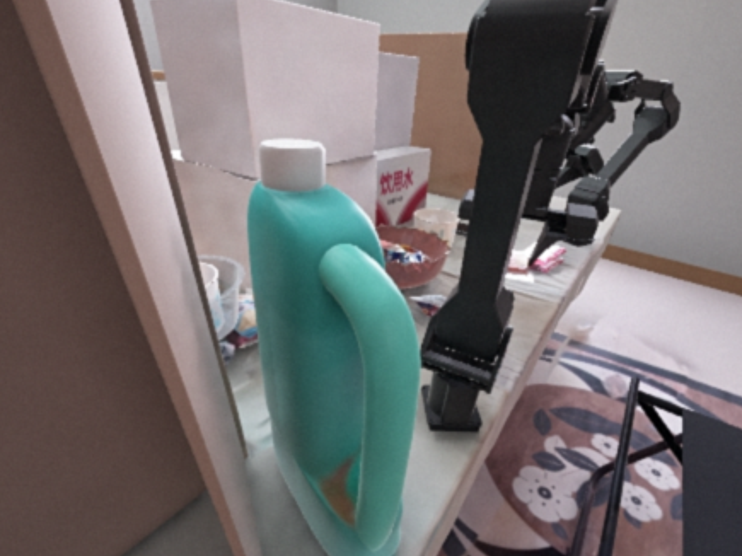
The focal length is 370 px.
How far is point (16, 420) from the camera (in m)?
0.22
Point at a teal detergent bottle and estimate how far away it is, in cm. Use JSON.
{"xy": [307, 304], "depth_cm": 21.5}
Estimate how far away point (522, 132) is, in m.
0.27
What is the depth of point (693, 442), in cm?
69.5
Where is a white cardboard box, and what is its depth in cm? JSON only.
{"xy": [284, 65], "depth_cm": 53.8}
